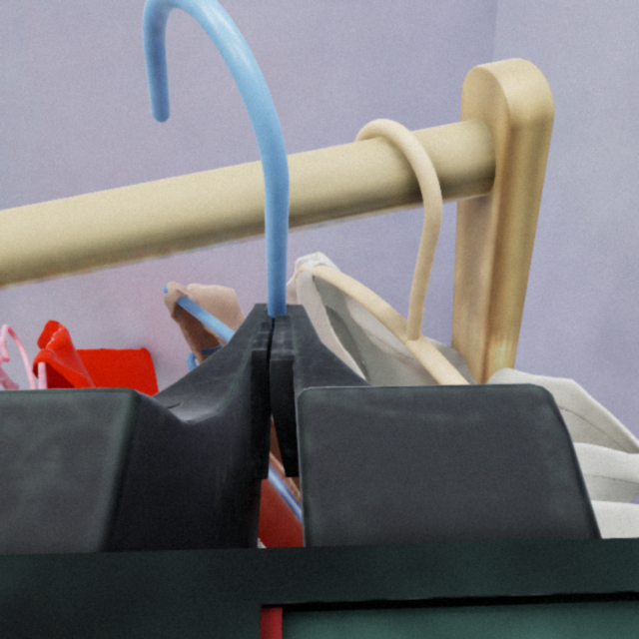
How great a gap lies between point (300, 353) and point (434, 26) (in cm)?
50.4

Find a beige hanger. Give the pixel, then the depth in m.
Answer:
[414,345], 0.240 m

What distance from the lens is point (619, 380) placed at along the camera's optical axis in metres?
0.493

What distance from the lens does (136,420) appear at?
0.038 metres

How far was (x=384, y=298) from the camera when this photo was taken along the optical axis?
2.230ft

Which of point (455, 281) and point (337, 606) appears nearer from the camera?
point (337, 606)

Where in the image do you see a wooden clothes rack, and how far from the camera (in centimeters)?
(510, 123), 17.3 centimeters

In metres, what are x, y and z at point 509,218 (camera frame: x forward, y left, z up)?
(0.196, -0.075, 0.040)

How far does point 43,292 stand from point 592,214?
1.827 ft

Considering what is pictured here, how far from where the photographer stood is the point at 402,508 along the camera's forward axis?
1.35 inches

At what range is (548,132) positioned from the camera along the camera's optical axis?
176 mm

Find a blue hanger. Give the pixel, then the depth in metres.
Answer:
[243, 68], 0.087 metres

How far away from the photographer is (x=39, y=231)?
0.183 m

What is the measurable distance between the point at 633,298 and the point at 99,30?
1.691ft

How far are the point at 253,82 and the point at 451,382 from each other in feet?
0.563

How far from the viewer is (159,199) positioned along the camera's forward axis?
0.185 m

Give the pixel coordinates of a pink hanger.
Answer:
[5,328]

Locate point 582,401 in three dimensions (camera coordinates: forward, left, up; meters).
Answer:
(0.245, -0.129, -0.040)

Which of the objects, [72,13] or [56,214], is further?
[72,13]

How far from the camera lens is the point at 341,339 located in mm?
481

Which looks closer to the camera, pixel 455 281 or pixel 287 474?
pixel 287 474
